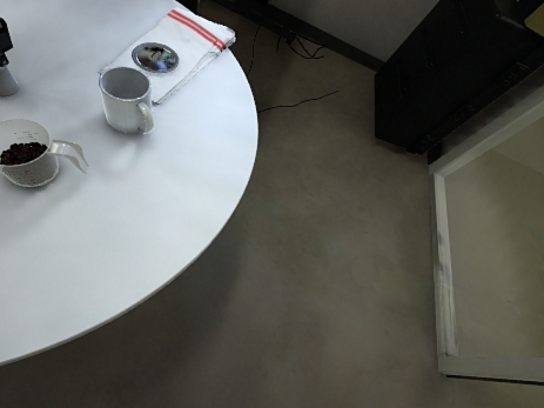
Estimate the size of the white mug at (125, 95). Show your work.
Physical size: about 12.3 cm
Opposite edges: (124, 65), (128, 132)
Size in the image = sqrt((128 - 124)^2 + (132 - 65)^2) = 67 px
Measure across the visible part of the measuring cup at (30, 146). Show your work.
Physical size: about 9.7 cm
Opposite edges: (11, 182), (42, 125)
Size in the image = sqrt((42 - 11)^2 + (182 - 125)^2) = 65 px
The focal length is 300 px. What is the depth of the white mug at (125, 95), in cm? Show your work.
Distance = focal length * physical size / size in the image = 300 * 12.3 / 67 = 55.1 cm
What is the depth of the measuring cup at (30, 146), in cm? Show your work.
Distance = focal length * physical size / size in the image = 300 * 9.7 / 65 = 44.8 cm
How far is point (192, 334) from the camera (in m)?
1.089
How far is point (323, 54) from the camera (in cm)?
221.1
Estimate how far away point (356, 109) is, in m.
2.034
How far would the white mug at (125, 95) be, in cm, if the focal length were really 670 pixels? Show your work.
Distance = focal length * physical size / size in the image = 670 * 12.3 / 67 = 123.0 cm
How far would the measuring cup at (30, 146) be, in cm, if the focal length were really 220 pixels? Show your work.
Distance = focal length * physical size / size in the image = 220 * 9.7 / 65 = 32.8 cm
